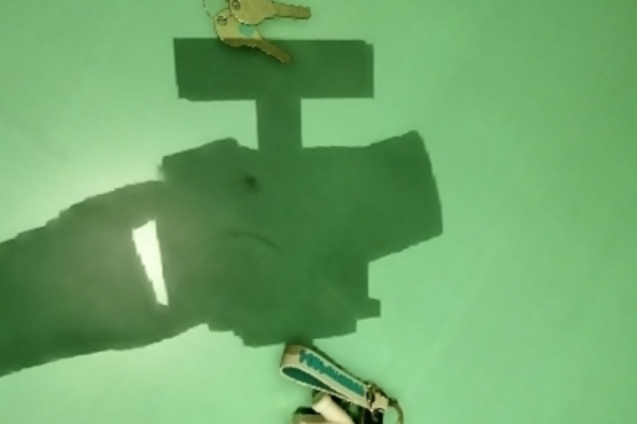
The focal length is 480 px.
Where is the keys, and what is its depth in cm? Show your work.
Position in the image: (234, 26)
Edges: (215, 30), (294, 5)
Size in the image = √((294 - 215)² + (30 - 5)²) = 83 px
True size ≈ 4.5 cm
Depth = focal length · true size / size in the image = 480 · 4.5 / 83 = 26.0 cm
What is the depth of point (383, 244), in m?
0.308
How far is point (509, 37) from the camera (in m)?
0.313
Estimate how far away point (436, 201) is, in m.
0.315
